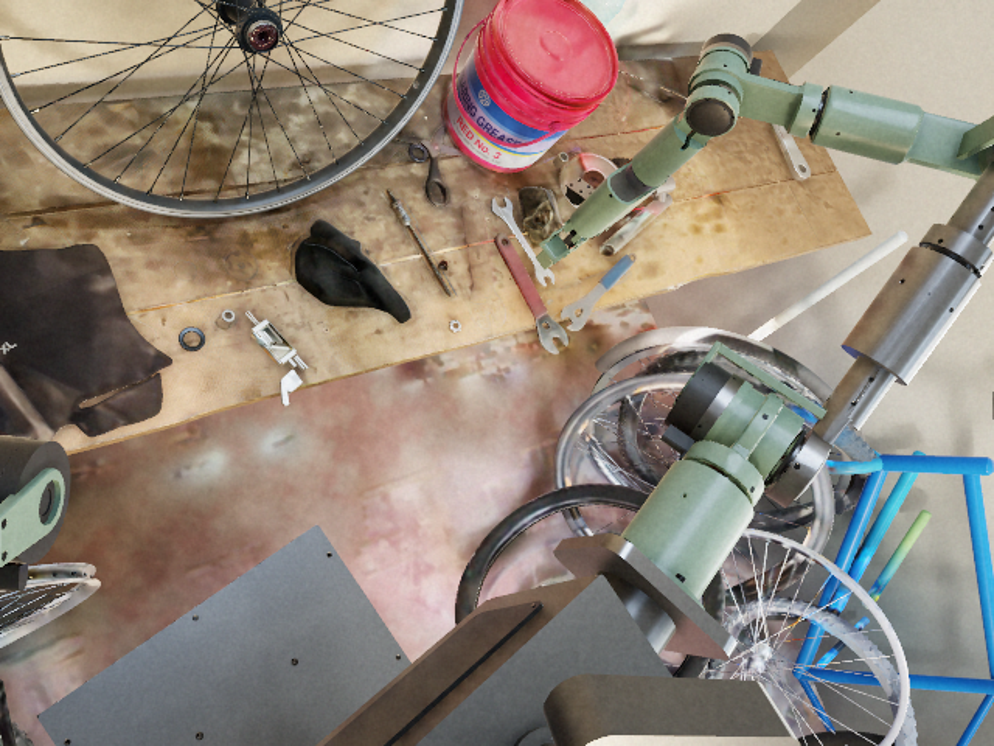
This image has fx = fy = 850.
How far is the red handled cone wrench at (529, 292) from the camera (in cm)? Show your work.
Real span ≈ 17.4 cm
Opposite edges: (500, 233), (552, 337)
Apparent span = √((552 - 500)² + (337 - 233)²) = 116 px
Depth = focal length · real span / apparent span = 850 · 17.4 / 116 = 127.5 cm
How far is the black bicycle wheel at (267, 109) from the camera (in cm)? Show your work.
Real span ≈ 47.0 cm
Opposite edges: (8, 109), (417, 109)
Apparent span = 417 - 8 = 409 px
Depth = focal length · real span / apparent span = 850 · 47.0 / 409 = 97.7 cm
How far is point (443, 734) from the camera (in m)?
0.597
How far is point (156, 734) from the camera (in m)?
1.375
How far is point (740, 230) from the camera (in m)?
1.505
